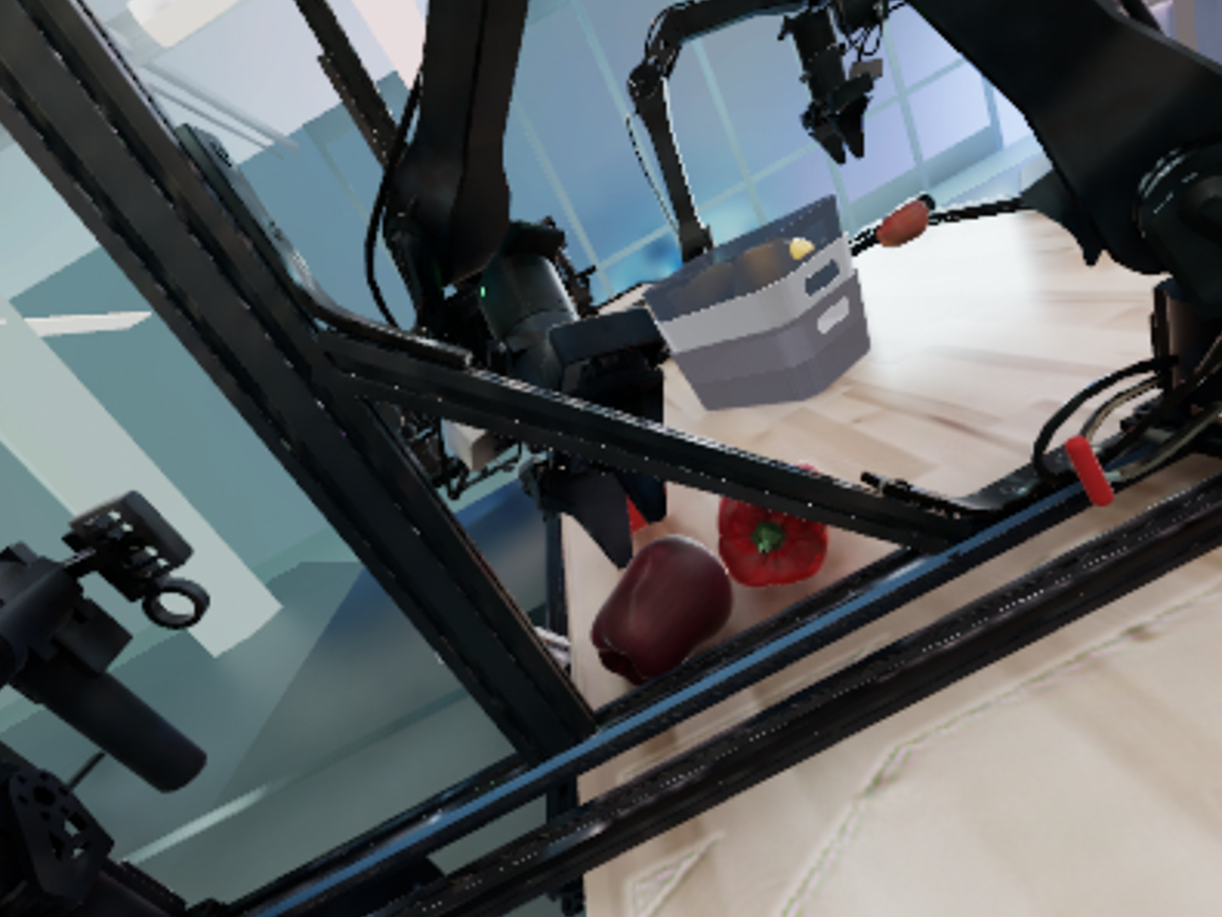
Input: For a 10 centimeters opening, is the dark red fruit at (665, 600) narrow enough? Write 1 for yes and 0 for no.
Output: 1
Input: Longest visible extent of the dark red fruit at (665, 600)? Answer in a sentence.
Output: The longest visible dimension of the dark red fruit at (665, 600) is 8.7 centimeters.
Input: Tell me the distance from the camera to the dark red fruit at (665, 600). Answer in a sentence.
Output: Along the camera's viewing axis, the dark red fruit at (665, 600) is 30.6 centimeters out.
